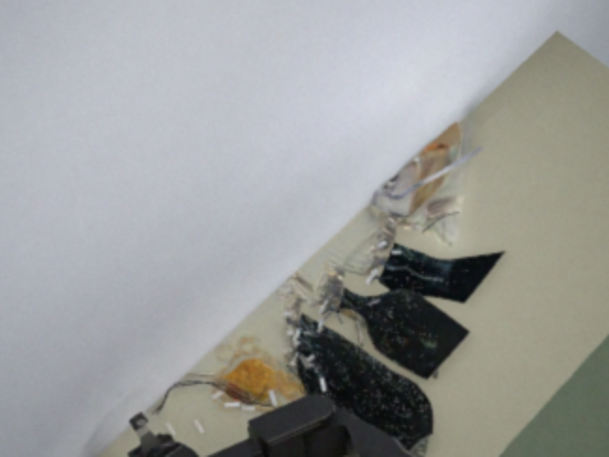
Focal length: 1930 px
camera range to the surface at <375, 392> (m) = 4.1
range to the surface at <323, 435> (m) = 3.7
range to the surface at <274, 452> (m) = 3.7
